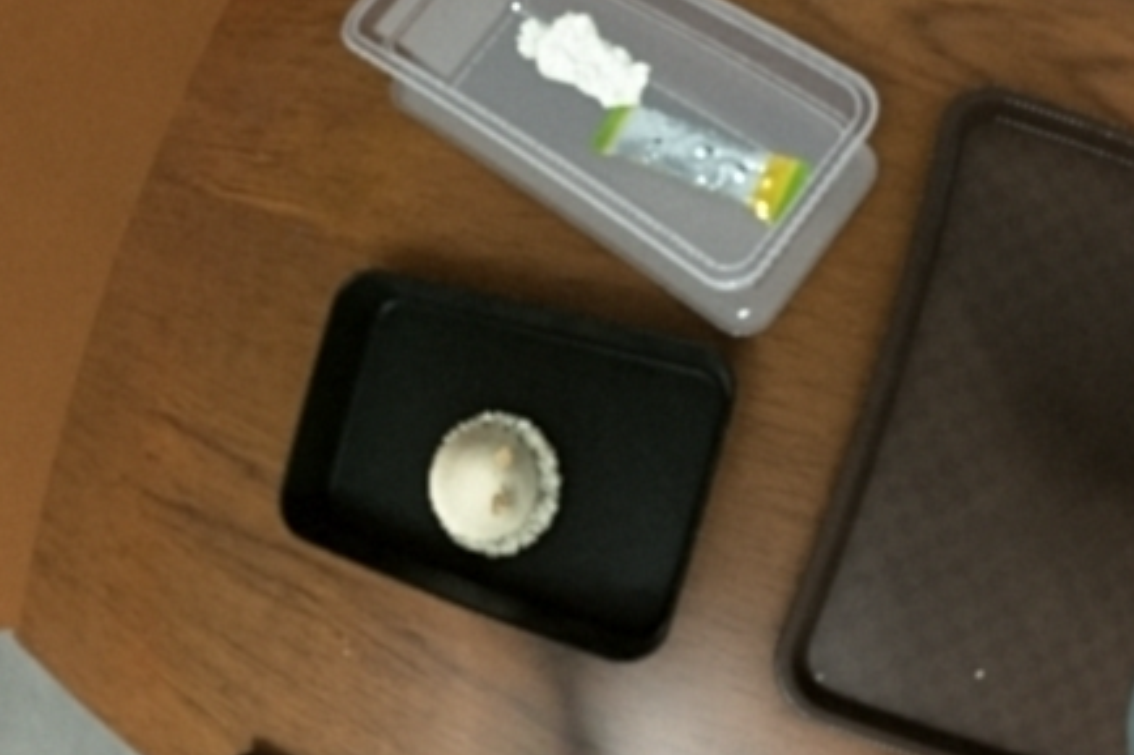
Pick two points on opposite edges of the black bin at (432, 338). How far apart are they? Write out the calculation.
Real size ≈ 19.1 cm
Edge pixels: (460, 608), (546, 305)
Size in the image = √((546 − 460)² + (608 − 305)²) = 315 px
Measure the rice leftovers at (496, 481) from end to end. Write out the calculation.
Real size ≈ 8.6 cm
Edge pixels: (472, 545), (519, 421)
Size in the image = √((519 − 472)² + (545 − 421)²) = 133 px
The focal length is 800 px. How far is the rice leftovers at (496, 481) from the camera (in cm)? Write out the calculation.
Depth = focal length × real size ÷ size in the image = 800 × 8.6 ÷ 133 = 51.7 cm
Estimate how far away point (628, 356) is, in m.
0.497
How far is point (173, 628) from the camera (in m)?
0.584
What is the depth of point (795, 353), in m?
0.470
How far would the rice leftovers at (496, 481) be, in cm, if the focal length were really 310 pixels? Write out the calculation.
Depth = focal length × real size ÷ size in the image = 310 × 8.6 ÷ 133 = 20.0 cm
